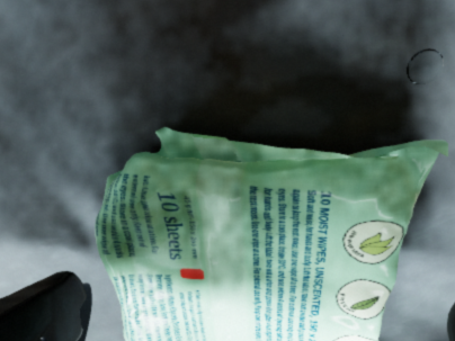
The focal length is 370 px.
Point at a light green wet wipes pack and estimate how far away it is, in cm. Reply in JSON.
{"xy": [223, 229], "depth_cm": 8.1}
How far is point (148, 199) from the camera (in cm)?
8.0
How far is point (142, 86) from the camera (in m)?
0.08
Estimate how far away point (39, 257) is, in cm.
10.9
